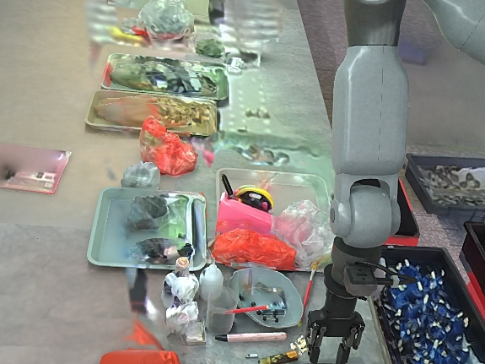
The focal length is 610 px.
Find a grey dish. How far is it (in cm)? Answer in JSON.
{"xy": [247, 279], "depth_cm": 125.2}
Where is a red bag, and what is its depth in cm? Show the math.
Pixel: (170, 156)
Edge pixels: (140, 131), (189, 173)
Apparent size = sqrt((189 - 140)^2 + (173 - 131)^2) = 65 px
Real size ≈ 15.9 cm
Distance = focal length * real size / apparent size = 610 * 15.9 / 65 = 149.2 cm
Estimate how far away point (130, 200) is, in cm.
142.0
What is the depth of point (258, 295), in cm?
123.5
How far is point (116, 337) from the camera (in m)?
1.117
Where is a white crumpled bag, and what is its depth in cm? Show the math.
Pixel: (182, 304)
Edge pixels: (180, 271), (180, 334)
Apparent size = 334 - 271 = 63 px
Real size ≈ 12.0 cm
Distance = focal length * real size / apparent size = 610 * 12.0 / 63 = 116.2 cm
